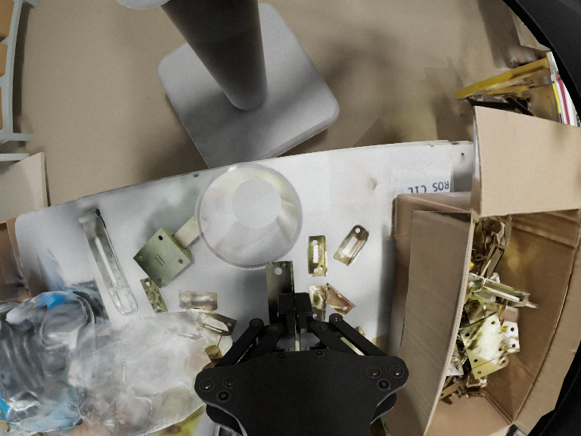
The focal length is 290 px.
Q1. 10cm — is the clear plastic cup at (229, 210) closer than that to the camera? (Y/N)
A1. N.

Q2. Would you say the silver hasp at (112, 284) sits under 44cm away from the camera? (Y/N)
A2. Y.

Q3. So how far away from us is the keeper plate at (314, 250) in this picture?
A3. 26cm.

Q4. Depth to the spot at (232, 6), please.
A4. 28cm.

